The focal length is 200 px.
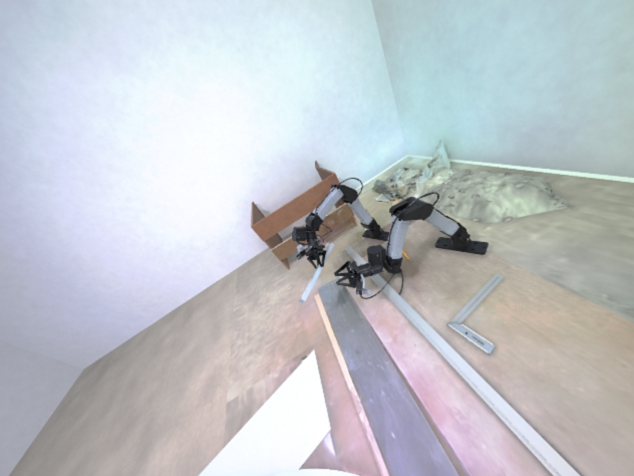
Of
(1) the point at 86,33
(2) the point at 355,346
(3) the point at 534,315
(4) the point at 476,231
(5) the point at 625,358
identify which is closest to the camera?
(5) the point at 625,358

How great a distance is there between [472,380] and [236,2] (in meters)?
2.21

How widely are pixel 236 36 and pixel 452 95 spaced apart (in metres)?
1.47

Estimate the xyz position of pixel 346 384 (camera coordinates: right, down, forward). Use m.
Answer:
(0.120, 0.591, 0.798)

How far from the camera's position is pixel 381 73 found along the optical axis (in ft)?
5.39

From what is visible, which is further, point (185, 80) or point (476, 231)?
point (185, 80)

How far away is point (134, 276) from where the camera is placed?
174.6 centimetres

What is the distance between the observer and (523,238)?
887 millimetres

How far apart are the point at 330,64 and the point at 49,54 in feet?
5.46

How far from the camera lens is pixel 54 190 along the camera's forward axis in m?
1.35

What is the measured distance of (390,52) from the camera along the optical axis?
152.7 cm

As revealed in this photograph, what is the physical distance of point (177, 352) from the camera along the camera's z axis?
1463mm

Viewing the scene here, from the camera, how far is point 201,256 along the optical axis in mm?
1846

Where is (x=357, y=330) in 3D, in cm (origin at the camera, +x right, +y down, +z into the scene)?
(19.2, 43.9, 93.2)

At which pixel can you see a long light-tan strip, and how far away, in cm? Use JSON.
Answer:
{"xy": [359, 406], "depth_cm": 72.3}

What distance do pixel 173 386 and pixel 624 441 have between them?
1832 mm

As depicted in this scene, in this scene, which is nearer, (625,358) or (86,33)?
(625,358)

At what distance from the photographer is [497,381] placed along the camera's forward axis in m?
0.58

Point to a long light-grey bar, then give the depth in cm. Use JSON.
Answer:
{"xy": [469, 377], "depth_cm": 59.9}
